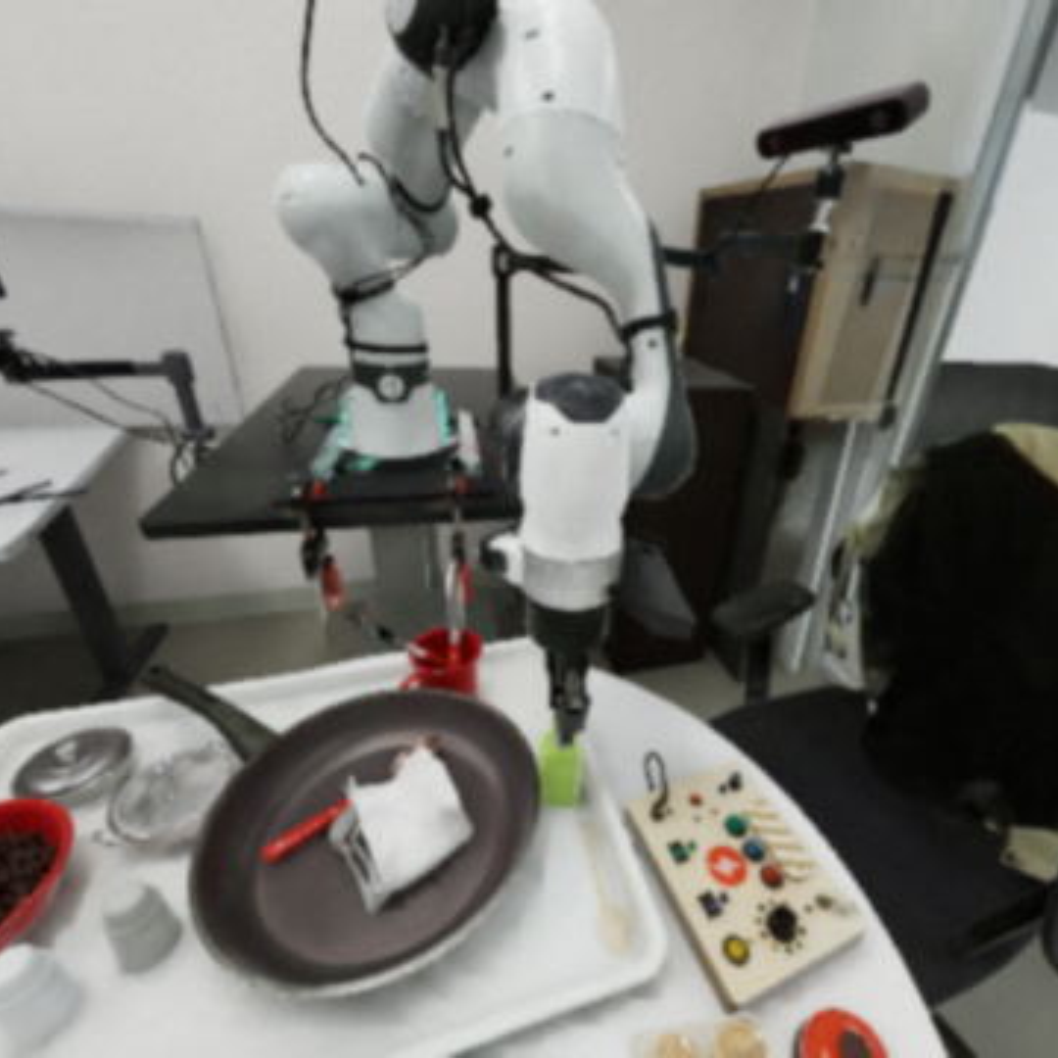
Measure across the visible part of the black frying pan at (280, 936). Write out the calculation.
Real span ≈ 29.3 cm
Edge pixels: (314, 995), (342, 702)
Apparent span = √((342 - 314)² + (995 - 702)²) = 294 px
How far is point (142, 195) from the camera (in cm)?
142.7
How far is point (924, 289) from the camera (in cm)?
137.4
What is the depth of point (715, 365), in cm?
179.2
